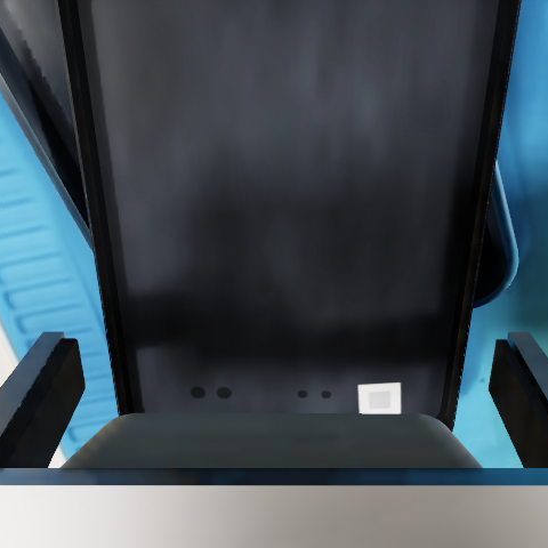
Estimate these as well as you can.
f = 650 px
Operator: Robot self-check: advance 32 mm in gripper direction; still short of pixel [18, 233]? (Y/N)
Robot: N
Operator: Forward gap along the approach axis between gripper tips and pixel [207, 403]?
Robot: It's 13 mm.
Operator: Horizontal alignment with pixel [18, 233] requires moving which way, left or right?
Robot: Confirmed: left.
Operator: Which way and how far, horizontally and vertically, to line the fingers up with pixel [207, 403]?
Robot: You'd go 18 mm to the left and 20 mm down.
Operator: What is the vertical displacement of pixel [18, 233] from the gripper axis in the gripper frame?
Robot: 19 mm up relative to the gripper axis.
